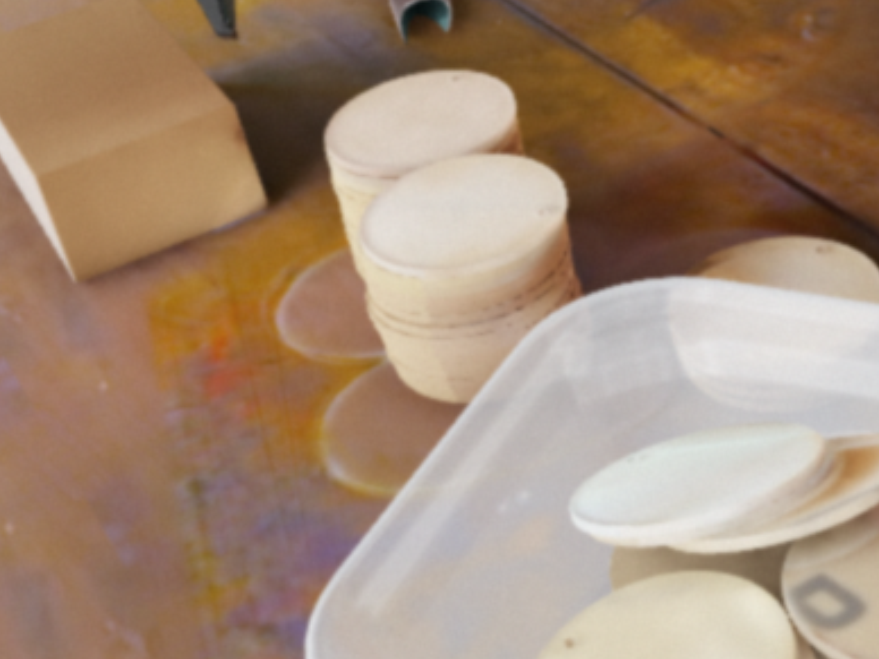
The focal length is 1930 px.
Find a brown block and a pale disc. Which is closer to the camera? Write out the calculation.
Brown block: at (84, 157), depth: about 50.4 cm
Pale disc: at (637, 488), depth: about 35.6 cm
Depths: 35.6 < 50.4
Closer to the camera: pale disc
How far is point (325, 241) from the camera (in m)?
0.51
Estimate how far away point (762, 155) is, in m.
0.51
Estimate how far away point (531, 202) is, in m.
0.43
